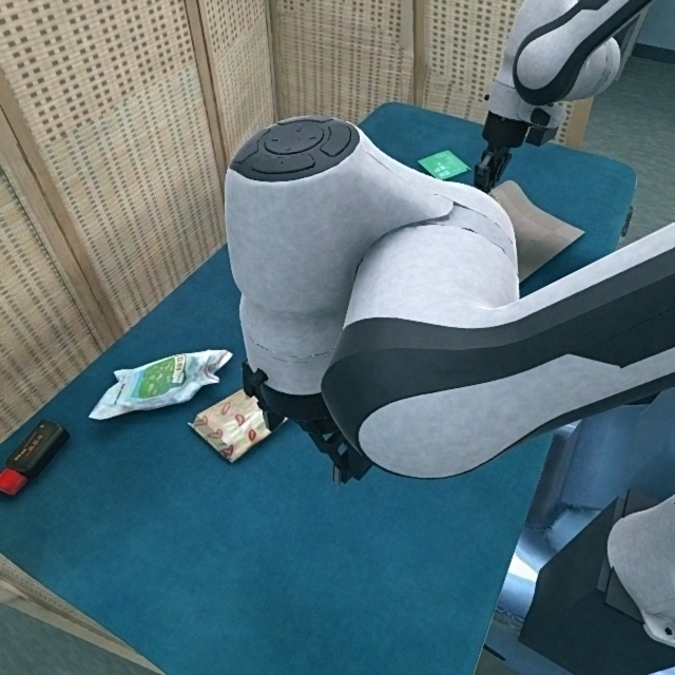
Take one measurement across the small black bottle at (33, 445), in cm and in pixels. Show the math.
True size: about 4.9 cm
Edge pixels: (24, 437), (50, 460)
Apparent size = sqrt((50 - 24)^2 + (460 - 437)^2) = 35 px
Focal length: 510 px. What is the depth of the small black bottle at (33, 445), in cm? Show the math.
Depth = focal length * true size / apparent size = 510 * 4.9 / 35 = 71.4 cm
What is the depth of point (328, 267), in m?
0.286
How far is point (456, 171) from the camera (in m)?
1.242
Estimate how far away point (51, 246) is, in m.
1.015
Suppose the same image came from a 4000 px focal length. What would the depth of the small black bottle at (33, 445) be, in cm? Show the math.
Depth = focal length * true size / apparent size = 4000 * 4.9 / 35 = 560.0 cm
